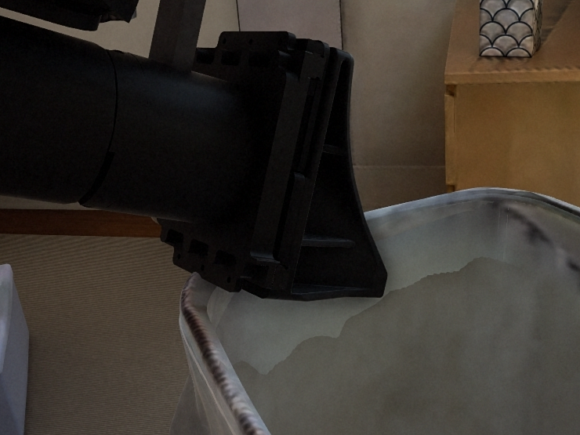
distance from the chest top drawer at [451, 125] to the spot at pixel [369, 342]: 124.9 centimeters
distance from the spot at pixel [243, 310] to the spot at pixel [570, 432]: 17.8 centimeters
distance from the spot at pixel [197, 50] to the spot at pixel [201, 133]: 7.2 centimeters
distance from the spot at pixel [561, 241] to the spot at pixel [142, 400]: 166.3 centimeters
